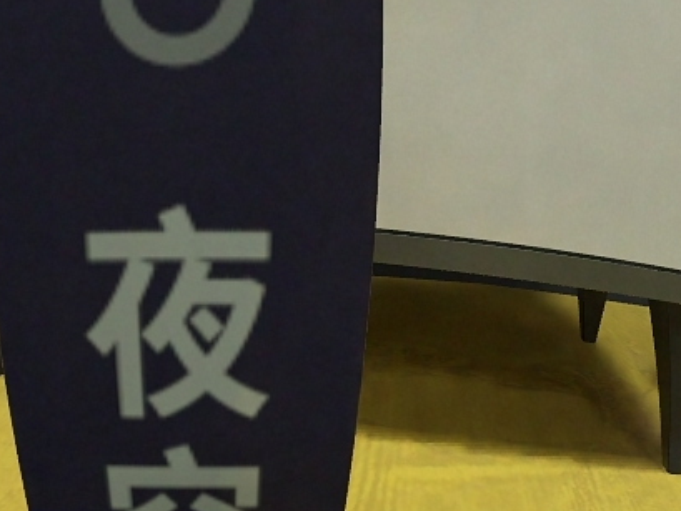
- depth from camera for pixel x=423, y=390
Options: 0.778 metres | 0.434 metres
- 0.434 metres
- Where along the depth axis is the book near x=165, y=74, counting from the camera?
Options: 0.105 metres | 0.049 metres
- 0.049 metres
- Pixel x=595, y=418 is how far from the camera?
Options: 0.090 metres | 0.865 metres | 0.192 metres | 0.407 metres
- 0.407 metres
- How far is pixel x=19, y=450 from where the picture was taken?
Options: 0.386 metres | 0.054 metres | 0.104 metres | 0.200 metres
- 0.054 metres
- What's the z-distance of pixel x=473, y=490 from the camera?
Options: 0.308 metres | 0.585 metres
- 0.308 metres
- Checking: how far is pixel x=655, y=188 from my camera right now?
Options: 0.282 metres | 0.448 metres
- 0.282 metres
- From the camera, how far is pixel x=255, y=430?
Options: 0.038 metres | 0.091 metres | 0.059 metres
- 0.059 metres
